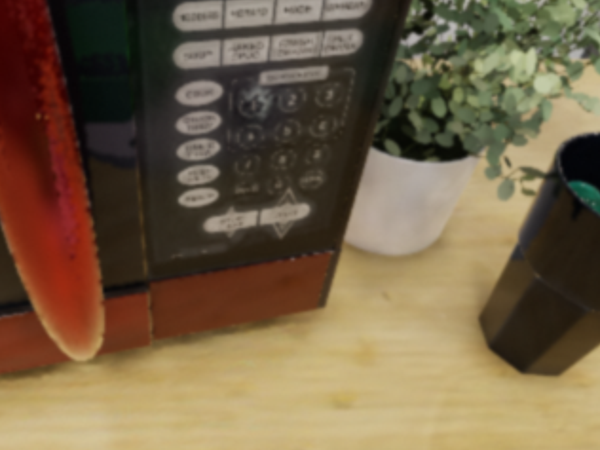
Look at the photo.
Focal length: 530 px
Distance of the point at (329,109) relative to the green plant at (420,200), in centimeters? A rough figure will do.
approx 15 cm
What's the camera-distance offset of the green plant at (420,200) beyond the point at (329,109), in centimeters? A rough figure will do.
About 13 cm further away.
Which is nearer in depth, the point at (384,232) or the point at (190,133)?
The point at (190,133) sits closer.
